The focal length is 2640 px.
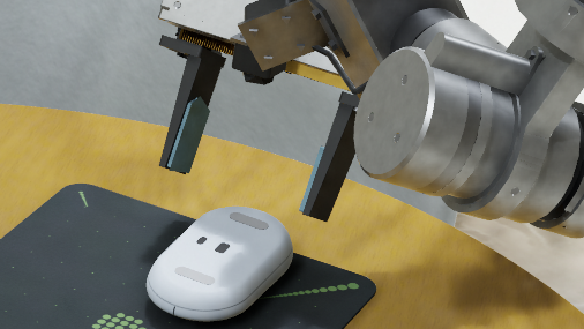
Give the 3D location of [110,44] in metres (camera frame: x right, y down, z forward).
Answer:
(-0.154, -0.102, 2.237)

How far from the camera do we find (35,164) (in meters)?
1.59

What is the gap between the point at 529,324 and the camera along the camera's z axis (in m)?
1.48

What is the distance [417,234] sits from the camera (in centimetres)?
155.4

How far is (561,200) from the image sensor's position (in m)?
1.00

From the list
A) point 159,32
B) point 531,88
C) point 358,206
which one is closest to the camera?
point 531,88

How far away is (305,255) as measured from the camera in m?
1.52

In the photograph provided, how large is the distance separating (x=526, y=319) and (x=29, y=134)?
0.34 meters

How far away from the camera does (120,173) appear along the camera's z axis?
62.43 inches

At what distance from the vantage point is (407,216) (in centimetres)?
157.1

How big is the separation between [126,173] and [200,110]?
99 millimetres

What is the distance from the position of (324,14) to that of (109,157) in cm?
45.6

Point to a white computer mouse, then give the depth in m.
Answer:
(259,253), 1.469 m

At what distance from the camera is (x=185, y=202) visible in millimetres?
1563

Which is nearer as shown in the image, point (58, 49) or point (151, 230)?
point (151, 230)

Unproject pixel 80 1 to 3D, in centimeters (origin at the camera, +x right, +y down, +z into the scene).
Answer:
(-18.0, -13.8, 224.7)

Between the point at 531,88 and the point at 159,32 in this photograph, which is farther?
the point at 159,32

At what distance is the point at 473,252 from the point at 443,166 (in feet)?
1.90
